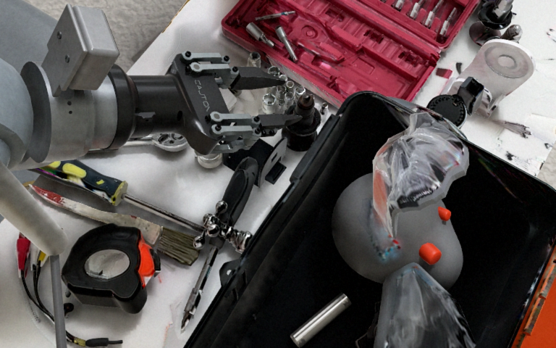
the black tape measure @ <98, 257> est. width (cm) = 8.7
the clear plastic bag @ <402, 193> depth value (cm) = 49.0
Euclidean the black tape measure @ <98, 257>–the clear plastic bag @ <402, 193> (cm) = 29.5
